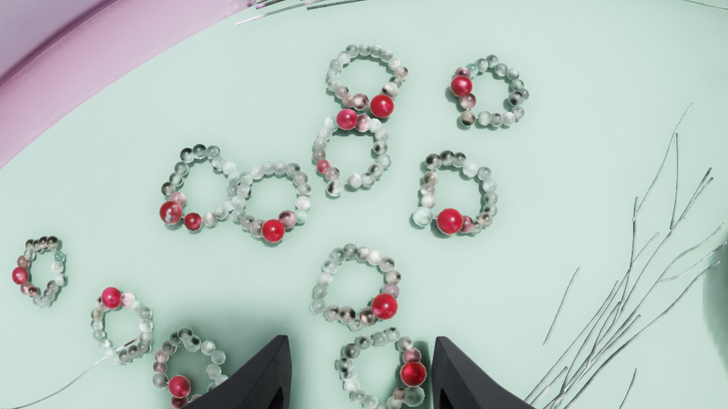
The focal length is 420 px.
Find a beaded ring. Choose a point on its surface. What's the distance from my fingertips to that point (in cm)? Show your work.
Where the fingertips would meet: pixel (361, 353), depth ≈ 11.7 cm
Beaded ring: pixel (415, 394), depth ≈ 11.9 cm
Ahead = object depth - fingertip depth = 11.9 - 11.7 = 0.2 cm
Right of the fingertips ≈ 1.6 cm
Down from the fingertips ≈ 1.4 cm
Straight-line distance = √(ahead² + right² + down²) = √(0.2² + 1.6² + 1.4²) = 2.1 cm
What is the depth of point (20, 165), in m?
0.138
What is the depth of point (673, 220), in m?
0.126
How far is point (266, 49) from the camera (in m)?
0.138
